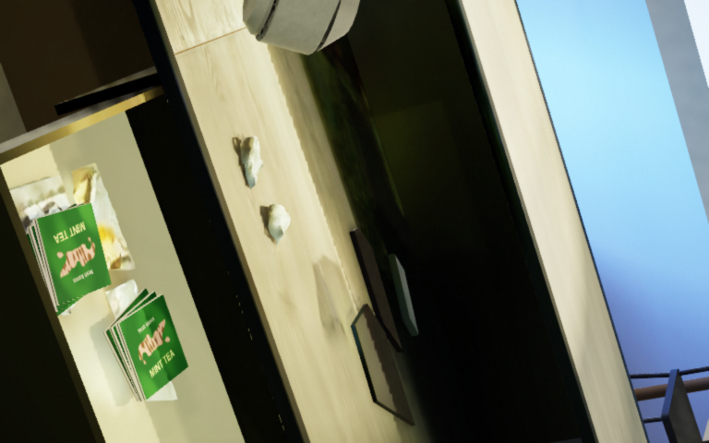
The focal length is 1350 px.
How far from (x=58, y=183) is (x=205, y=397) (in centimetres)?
43.2

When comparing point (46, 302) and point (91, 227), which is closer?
point (46, 302)

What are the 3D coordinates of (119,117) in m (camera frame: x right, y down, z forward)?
(-0.349, -0.154, 2.008)

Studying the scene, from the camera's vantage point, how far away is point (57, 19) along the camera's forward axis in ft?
8.809

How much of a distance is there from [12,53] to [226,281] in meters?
0.959

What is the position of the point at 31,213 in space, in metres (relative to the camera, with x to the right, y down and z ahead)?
(-0.416, -0.010, 1.744)

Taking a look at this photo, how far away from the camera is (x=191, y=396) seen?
6.621ft

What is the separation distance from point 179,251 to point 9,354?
0.529 metres

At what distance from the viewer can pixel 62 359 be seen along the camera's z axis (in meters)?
1.538

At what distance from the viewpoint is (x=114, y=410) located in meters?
1.840

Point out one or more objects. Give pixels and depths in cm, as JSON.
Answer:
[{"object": "white crumpled tissue", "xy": [280, 222], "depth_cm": 196.5}]

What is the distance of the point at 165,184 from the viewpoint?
2.037 meters

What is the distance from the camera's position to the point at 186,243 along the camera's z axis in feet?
6.742

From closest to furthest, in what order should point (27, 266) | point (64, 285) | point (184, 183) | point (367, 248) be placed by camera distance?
point (27, 266)
point (64, 285)
point (184, 183)
point (367, 248)

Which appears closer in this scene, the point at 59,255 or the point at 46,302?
the point at 46,302

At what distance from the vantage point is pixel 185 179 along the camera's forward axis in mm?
2023

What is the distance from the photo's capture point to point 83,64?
269.4 centimetres

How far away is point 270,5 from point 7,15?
1548 mm
